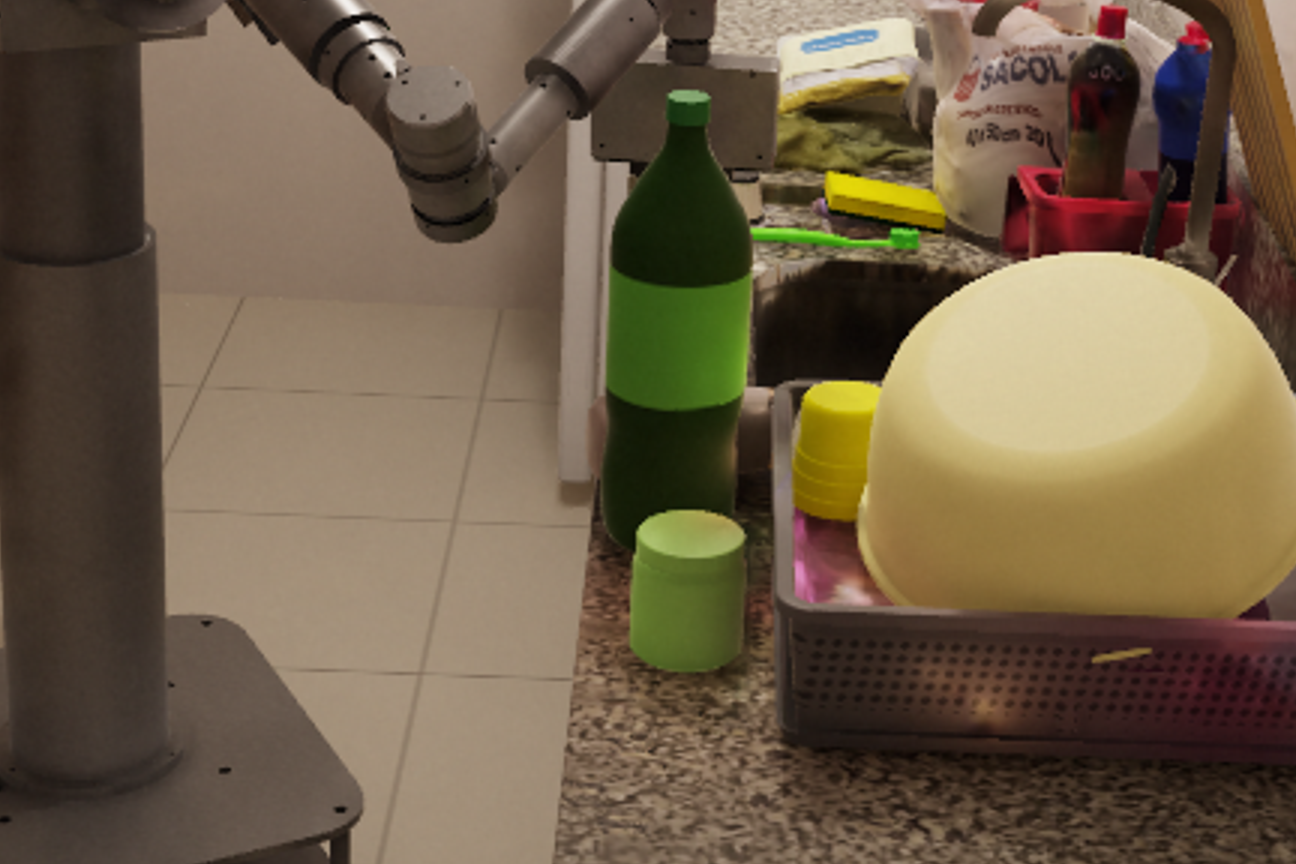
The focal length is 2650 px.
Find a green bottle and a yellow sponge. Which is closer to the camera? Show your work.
Green bottle: at (685, 403), depth ≈ 180.2 cm
Yellow sponge: at (898, 205), depth ≈ 251.0 cm
Compare the depths: 180.2 < 251.0
Answer: green bottle
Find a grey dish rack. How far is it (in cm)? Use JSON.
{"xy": [817, 649], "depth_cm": 161.2}
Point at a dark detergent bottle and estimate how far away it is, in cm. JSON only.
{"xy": [1093, 127], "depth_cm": 236.2}
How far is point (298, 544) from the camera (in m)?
3.79
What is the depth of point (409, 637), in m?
3.56
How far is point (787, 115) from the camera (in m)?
2.65
